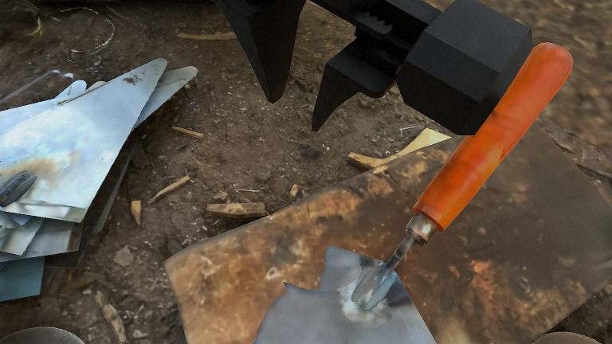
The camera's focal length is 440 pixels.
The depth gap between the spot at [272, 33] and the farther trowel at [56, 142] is 16.6 cm.
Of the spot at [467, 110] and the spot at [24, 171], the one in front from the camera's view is the spot at [467, 110].
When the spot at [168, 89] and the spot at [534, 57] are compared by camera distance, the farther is the spot at [168, 89].
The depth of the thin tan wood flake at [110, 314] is 35.3 cm.
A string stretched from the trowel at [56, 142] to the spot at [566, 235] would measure 44.6 cm.
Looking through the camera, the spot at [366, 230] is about 34.5 cm away.
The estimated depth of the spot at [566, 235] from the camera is 35.9 cm.
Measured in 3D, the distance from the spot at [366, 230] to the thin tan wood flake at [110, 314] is 21.7 cm.
